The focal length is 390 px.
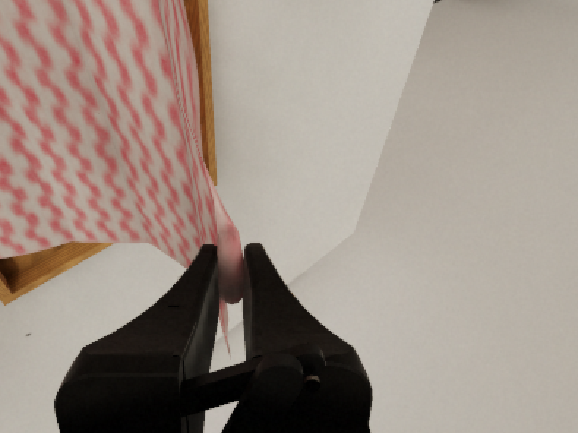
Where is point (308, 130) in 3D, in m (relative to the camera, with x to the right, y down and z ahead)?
(0.020, -0.115, 0.499)

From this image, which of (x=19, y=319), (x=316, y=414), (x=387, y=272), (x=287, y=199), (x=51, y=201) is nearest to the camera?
(x=316, y=414)

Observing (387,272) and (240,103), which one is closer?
(240,103)

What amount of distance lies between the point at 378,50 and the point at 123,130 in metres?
0.410

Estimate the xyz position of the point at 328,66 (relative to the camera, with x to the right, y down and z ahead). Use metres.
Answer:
(0.043, -0.179, 0.441)

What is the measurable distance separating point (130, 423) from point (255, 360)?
28 mm

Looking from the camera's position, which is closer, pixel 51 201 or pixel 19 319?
pixel 51 201

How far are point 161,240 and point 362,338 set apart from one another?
0.572 metres

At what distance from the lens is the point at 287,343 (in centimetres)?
8.9

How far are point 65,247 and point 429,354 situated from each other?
0.647 metres

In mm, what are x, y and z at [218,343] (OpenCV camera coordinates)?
(-131, 210, 719)

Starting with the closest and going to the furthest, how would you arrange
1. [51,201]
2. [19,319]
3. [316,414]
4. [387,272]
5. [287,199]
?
[316,414], [51,201], [19,319], [287,199], [387,272]

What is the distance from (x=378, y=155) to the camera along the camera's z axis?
0.733m

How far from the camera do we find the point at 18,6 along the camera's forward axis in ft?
0.456

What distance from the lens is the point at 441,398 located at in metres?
0.719

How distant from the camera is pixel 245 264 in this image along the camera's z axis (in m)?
0.139

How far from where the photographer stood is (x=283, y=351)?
78 millimetres

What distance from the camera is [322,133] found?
53.1cm

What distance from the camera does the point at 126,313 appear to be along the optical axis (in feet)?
1.517

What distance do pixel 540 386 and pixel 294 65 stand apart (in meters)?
0.689

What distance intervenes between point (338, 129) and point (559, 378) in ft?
1.904

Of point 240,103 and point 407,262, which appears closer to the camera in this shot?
point 240,103

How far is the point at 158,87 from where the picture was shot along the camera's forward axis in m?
0.149
